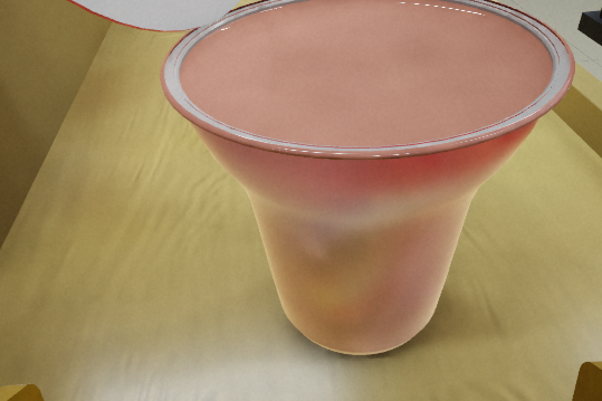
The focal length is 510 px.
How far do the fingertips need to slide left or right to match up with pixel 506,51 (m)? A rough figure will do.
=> 0.05 m right
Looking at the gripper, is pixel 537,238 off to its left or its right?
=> right
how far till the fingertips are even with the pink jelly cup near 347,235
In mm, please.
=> roughly 28 mm
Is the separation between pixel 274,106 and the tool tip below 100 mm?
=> yes
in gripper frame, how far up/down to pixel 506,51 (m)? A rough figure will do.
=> 0.05 m up
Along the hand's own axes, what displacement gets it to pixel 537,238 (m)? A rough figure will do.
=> 0.08 m right, 0.02 m down, 0.09 m forward
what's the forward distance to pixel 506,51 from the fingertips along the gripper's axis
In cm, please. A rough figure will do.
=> roughly 5 cm
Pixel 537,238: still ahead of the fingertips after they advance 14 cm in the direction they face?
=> no
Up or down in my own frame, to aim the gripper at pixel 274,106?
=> up
